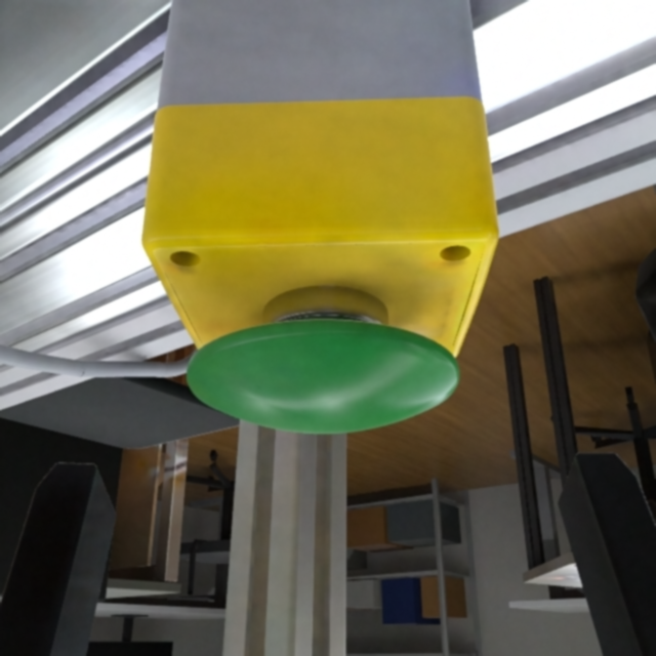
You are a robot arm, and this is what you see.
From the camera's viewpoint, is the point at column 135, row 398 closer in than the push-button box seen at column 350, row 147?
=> Nope
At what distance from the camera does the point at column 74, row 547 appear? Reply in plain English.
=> Roughly 4.3 inches.
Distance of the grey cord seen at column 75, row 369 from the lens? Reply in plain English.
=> Estimated at 13.1 inches.
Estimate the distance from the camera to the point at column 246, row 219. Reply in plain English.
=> Depth: 5.3 inches.
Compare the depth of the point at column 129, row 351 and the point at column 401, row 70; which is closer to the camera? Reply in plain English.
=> The point at column 401, row 70 is closer to the camera.
